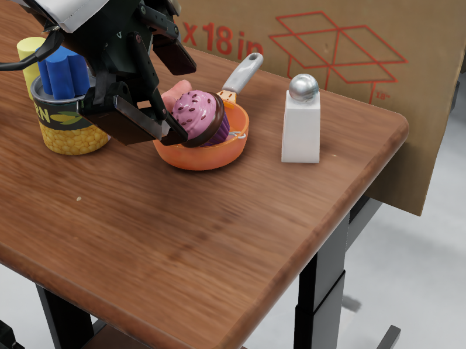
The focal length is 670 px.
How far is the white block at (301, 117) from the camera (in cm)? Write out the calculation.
Real size: about 3.0 cm
Endpoints: (284, 117), (319, 119)
Size in pixels = sqrt((319 - 284)^2 + (119 - 117)^2) = 35 px
Distance from the camera = focal length * real size / size in pixels = 670 * 3.0 / 35 = 57.4 cm
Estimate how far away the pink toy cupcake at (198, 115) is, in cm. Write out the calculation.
Real size: about 4.8 cm
Endpoints: (192, 90), (207, 146)
Size in pixels = sqrt((207 - 192)^2 + (146 - 90)^2) = 58 px
Distance from the camera = focal length * real size / size in pixels = 670 * 4.8 / 58 = 55.4 cm
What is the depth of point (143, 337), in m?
0.471
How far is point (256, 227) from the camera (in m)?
0.542
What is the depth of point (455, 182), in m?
1.769
